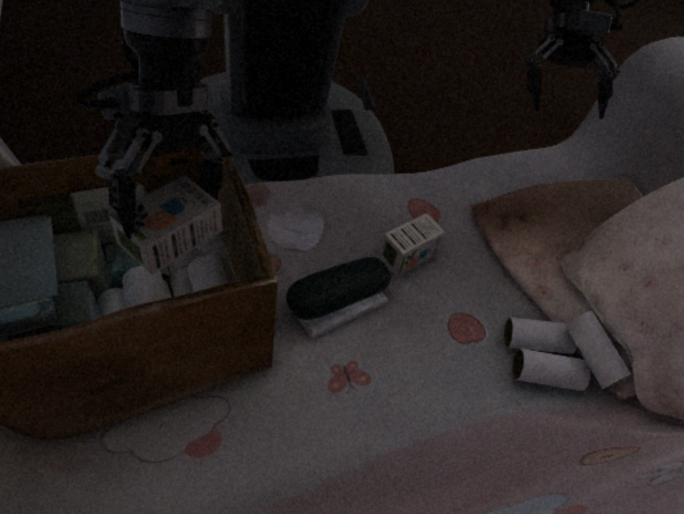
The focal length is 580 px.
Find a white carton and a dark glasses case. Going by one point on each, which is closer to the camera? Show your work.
White carton: pixel (175, 234), depth ≈ 57.5 cm
Dark glasses case: pixel (344, 292), depth ≈ 81.7 cm
Depths: 57.5 < 81.7
Answer: white carton
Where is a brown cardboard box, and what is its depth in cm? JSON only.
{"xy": [216, 321], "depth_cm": 64.0}
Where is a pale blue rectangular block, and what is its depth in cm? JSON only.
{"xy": [19, 246], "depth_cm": 67.6}
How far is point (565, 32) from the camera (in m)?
0.843
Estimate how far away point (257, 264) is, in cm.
67.4
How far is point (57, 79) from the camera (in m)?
1.759
